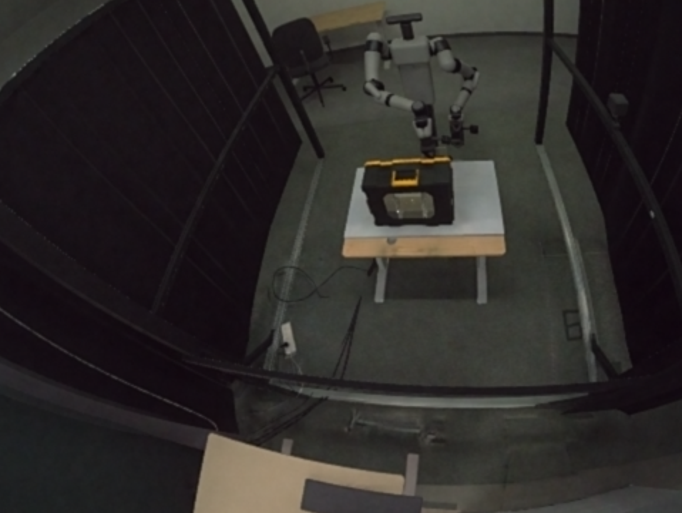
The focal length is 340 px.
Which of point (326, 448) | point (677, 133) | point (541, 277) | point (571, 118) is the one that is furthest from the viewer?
point (571, 118)

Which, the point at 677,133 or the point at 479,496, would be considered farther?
the point at 479,496

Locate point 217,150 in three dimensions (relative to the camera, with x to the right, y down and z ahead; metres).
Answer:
(-0.825, -0.703, 2.062)

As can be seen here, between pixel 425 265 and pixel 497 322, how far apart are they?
0.62m

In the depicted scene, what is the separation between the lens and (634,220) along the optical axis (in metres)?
1.38

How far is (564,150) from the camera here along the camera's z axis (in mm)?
2343

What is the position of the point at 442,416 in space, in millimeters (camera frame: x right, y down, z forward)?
(561, 896, 1677)

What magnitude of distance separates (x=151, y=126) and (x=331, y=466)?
1.76 metres

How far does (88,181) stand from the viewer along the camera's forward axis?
112.1 centimetres

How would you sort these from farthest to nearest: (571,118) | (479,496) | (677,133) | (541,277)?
(571,118) → (541,277) → (479,496) → (677,133)

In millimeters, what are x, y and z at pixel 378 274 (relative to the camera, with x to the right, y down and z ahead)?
(249, 120, 2253)

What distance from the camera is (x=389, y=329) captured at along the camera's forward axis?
80.84 inches

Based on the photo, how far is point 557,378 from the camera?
155.9 cm

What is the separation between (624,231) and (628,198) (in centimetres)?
21.1

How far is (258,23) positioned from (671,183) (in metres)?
2.67

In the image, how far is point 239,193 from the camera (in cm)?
236.8

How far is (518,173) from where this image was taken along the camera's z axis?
7.763ft

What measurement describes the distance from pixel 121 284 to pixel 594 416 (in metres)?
2.52

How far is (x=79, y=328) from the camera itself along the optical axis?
3.468 ft

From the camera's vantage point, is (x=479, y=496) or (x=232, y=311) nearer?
(x=479, y=496)

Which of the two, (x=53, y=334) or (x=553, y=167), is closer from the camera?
(x=53, y=334)

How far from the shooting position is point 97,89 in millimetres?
1117

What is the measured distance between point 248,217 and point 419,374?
1.61 m
